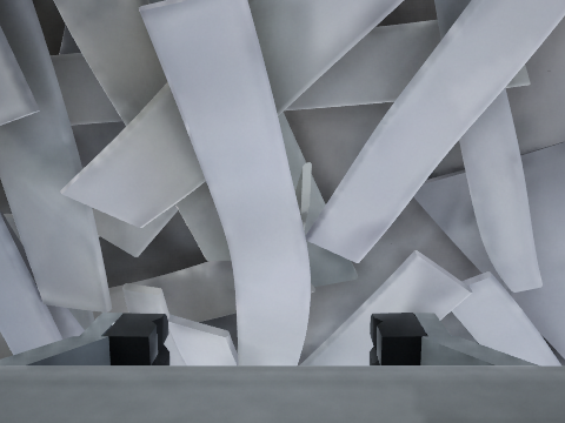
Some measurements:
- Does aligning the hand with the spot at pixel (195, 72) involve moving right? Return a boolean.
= False
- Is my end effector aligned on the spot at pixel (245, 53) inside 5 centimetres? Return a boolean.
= False
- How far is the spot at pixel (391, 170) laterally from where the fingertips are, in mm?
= 40 to the right
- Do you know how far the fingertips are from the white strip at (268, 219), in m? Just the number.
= 0.067
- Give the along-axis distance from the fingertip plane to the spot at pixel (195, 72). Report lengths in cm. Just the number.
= 3.3
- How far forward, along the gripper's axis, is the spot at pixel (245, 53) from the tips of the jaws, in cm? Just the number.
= 3.4
